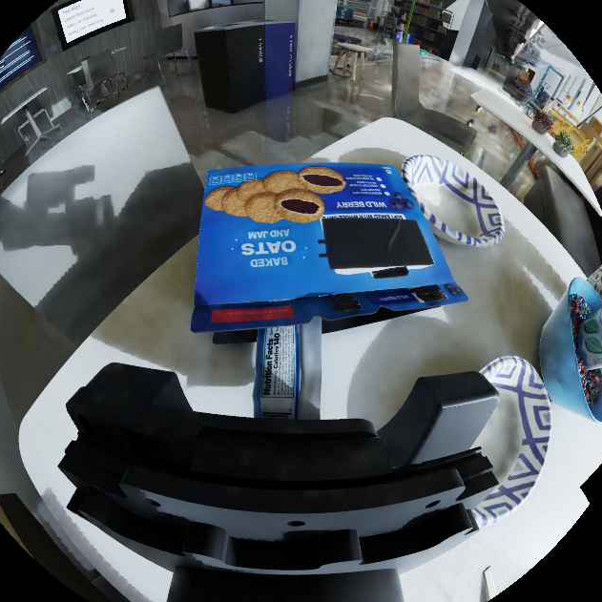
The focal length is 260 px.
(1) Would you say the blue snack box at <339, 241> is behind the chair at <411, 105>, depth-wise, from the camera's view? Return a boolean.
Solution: False
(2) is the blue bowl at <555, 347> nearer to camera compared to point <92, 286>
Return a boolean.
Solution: True
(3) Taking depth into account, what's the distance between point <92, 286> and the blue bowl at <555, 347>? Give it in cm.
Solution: 69.5
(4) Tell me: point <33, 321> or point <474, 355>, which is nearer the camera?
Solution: point <474, 355>
